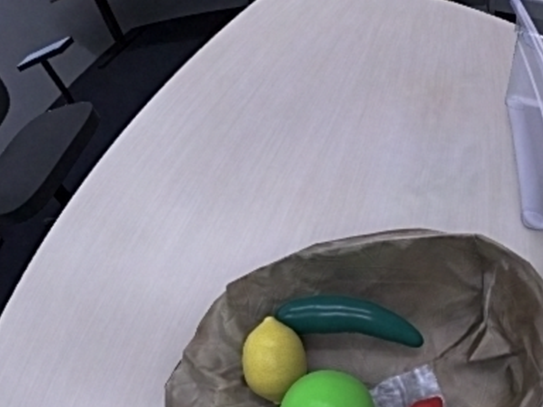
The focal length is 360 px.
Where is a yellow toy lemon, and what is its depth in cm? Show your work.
Pixel: (266, 346)
Endpoints: (250, 387), (295, 333)
Span in pixels = sqrt((295 - 250)**2 + (387 - 333)**2) = 70 px
Physical span ~ 3.5 cm
Depth = focal length * physical span / span in pixels = 360 * 3.5 / 70 = 18.0 cm
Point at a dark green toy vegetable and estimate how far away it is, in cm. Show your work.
Pixel: (341, 308)
Endpoints: (276, 311), (412, 325)
Span in pixels = sqrt((412 - 276)**2 + (325 - 311)**2) = 137 px
Physical span ~ 7.4 cm
Depth = focal length * physical span / span in pixels = 360 * 7.4 / 137 = 19.4 cm
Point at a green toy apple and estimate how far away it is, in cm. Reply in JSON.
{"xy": [334, 406], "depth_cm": 13.9}
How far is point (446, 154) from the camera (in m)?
0.26
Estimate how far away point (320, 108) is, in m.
0.32
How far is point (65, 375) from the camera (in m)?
0.21
